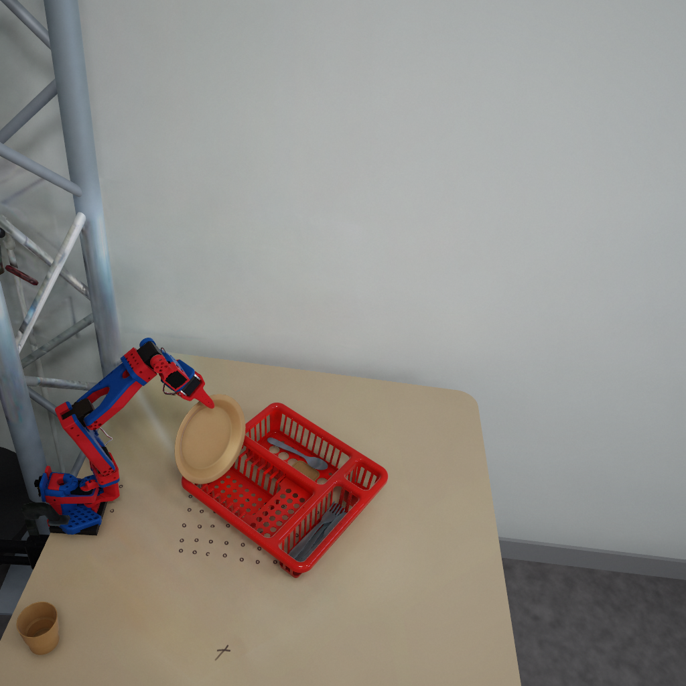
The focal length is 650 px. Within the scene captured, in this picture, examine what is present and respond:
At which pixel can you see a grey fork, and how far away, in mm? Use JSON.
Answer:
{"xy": [307, 538], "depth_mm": 1159}

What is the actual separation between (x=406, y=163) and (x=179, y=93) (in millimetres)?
445

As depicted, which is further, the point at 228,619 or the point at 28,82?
the point at 28,82

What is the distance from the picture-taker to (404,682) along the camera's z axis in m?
1.006

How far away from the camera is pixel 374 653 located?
3.395 ft

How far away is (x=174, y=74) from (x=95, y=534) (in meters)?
0.832

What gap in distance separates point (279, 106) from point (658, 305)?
92.4cm

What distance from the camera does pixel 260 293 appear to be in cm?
148.6

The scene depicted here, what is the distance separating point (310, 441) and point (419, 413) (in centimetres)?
26.6

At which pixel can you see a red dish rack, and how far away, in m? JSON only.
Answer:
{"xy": [304, 480], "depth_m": 1.191}

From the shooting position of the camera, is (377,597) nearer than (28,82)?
Yes

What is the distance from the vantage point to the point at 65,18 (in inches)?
39.76

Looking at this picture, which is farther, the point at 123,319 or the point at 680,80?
the point at 123,319

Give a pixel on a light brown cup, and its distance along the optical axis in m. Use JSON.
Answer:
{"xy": [31, 620], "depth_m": 0.972}

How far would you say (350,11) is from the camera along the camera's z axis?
3.634 feet

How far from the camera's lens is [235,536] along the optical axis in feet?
3.820

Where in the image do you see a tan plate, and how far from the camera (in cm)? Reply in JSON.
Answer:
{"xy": [214, 447], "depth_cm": 120.6}

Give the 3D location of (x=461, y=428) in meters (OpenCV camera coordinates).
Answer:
(0.262, 0.189, 1.446)

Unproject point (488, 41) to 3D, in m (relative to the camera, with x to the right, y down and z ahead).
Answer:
(0.250, -0.521, 1.126)

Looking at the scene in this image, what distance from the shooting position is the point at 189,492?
3.775 ft

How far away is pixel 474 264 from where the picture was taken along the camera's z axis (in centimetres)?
141.0
